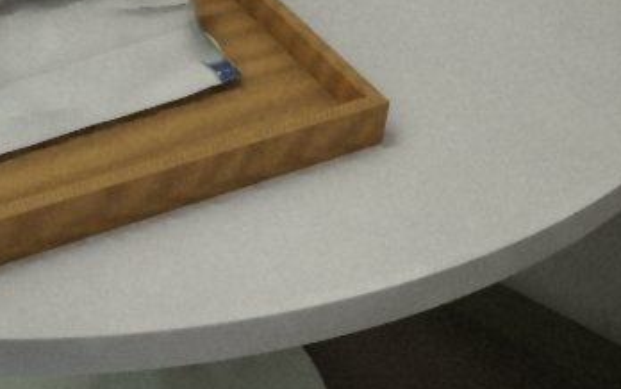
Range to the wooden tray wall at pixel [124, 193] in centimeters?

Around 37.4 centimeters.

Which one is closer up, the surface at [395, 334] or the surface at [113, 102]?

The surface at [113, 102].

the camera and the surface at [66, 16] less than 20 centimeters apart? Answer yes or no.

No.

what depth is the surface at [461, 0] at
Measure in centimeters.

Around 56.0 centimeters.

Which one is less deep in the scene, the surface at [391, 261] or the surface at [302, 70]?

The surface at [391, 261].

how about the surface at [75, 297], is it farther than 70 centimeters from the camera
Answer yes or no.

No.

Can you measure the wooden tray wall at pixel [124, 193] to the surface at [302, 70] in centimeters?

Around 14.1 centimeters.

